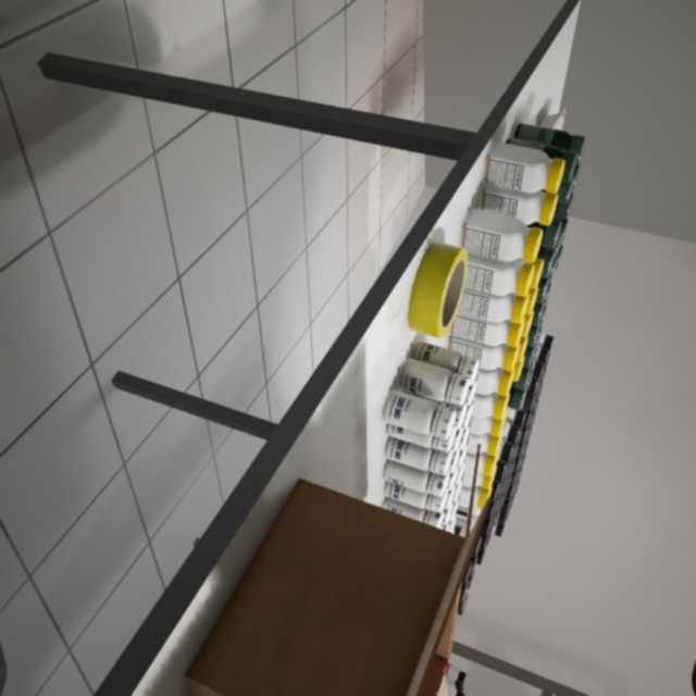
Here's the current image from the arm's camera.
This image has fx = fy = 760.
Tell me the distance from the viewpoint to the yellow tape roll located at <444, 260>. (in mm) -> 836 mm
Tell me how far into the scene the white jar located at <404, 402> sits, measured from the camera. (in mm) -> 857 mm
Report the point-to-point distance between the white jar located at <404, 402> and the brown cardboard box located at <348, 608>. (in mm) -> 322 mm
